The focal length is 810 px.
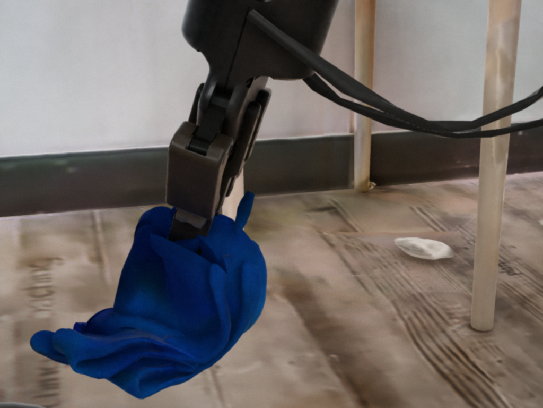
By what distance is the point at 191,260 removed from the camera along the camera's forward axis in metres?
0.462

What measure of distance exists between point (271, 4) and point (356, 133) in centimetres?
85.2

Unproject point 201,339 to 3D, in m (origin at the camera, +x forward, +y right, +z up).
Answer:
(0.486, -0.042, -0.081)

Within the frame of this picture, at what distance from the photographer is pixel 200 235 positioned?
471 millimetres

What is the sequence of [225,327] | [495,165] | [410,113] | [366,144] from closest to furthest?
1. [410,113]
2. [225,327]
3. [495,165]
4. [366,144]

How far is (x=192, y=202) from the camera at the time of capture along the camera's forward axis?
428mm

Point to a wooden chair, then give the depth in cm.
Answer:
(488, 221), 79.8 cm

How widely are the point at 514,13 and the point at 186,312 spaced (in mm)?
434

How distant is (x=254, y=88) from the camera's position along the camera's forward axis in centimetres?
43.3

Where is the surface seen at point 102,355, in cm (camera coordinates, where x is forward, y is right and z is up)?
(44.9, -9.3, -8.3)

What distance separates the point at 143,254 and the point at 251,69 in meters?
0.148

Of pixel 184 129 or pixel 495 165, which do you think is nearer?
pixel 184 129

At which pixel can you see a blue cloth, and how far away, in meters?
[207, 315], 0.474 meters

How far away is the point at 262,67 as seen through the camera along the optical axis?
1.320ft

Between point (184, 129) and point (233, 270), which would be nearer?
point (184, 129)

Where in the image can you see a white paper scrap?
(411, 247)

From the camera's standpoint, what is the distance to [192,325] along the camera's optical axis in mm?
482

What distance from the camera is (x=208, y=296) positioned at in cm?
46.7

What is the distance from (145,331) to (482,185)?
426 millimetres

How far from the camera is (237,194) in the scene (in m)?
0.957
